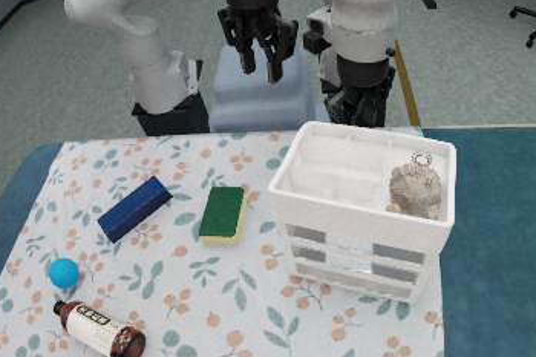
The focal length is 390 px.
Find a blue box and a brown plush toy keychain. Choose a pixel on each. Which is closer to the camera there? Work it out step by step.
Blue box: at (153, 189), depth ≈ 78.3 cm
Brown plush toy keychain: at (412, 195), depth ≈ 42.0 cm
Comparison: 42.0 < 78.3
Closer to the camera: brown plush toy keychain
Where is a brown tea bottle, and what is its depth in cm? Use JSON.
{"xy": [71, 314], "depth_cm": 59.8}
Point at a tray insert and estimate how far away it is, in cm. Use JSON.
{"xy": [349, 186], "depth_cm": 46.7}
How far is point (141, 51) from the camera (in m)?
0.868
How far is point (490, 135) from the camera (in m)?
0.707
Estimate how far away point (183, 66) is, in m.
1.014
